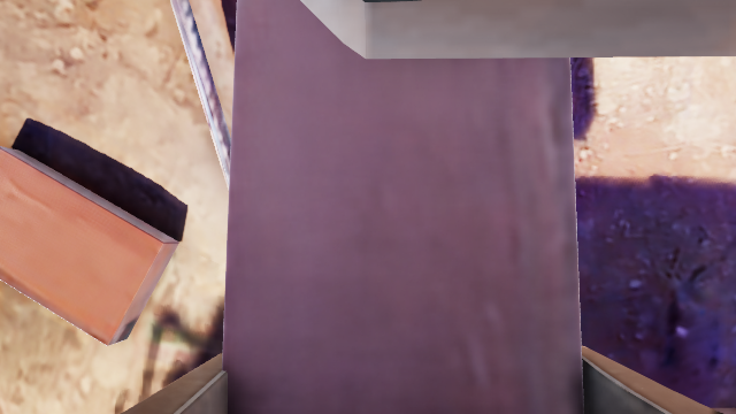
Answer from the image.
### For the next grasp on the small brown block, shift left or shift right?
left

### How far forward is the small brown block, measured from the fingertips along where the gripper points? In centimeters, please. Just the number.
15

